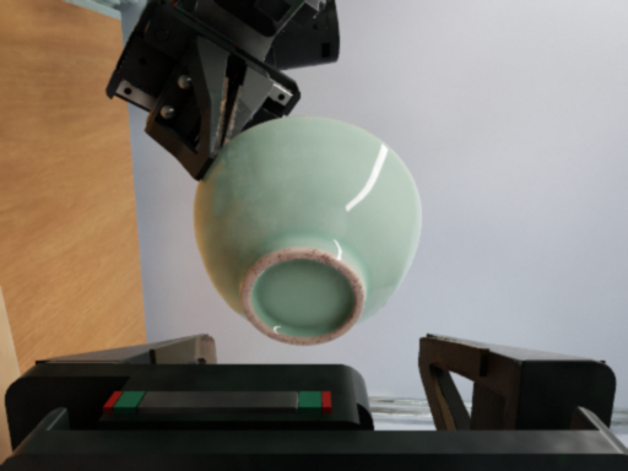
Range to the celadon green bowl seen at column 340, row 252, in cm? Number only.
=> 19.5
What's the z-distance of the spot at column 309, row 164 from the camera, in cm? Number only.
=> 20.2
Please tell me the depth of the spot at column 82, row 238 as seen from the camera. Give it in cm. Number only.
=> 63.4
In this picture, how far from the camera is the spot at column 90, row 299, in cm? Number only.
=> 66.0
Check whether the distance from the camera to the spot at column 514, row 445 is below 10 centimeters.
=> Yes.
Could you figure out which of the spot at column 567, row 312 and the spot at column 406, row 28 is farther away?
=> spot at column 567, row 312
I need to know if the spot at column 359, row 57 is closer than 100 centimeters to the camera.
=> Yes.
